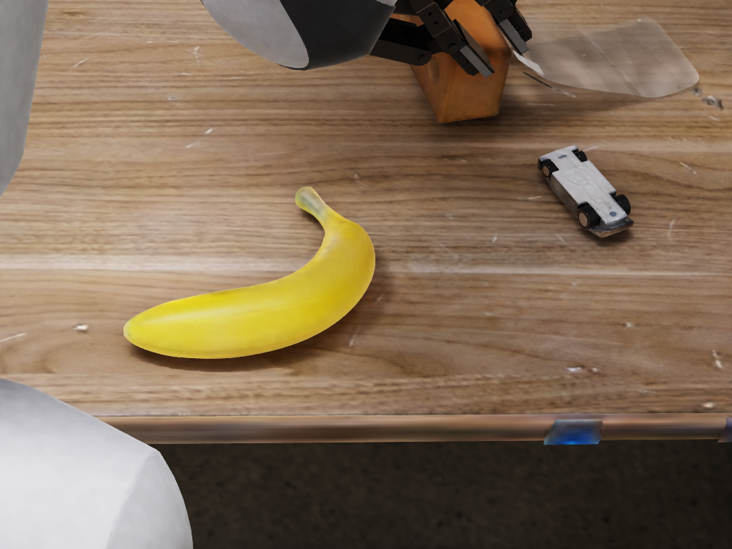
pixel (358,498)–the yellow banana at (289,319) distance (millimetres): 1081
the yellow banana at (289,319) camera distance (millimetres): 1127
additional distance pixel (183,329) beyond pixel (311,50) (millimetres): 171
